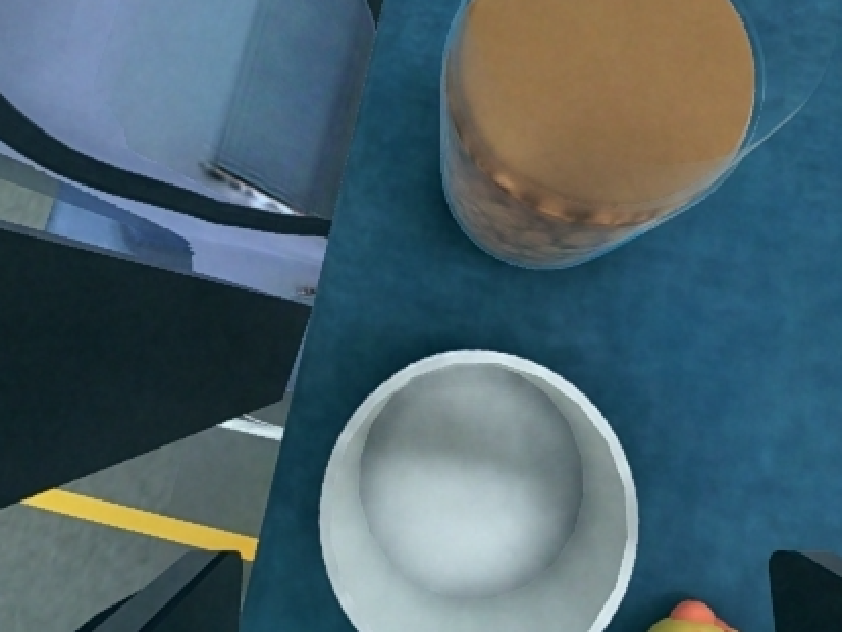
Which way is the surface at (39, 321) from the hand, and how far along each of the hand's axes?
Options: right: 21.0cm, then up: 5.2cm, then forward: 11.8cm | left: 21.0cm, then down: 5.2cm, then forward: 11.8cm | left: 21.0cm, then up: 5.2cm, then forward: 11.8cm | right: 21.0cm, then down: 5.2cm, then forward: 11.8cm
left: 21.0cm, then up: 5.2cm, then forward: 11.8cm
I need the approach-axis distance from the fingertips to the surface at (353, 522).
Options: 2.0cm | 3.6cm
3.6cm
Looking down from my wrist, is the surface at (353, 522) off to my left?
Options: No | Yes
Yes
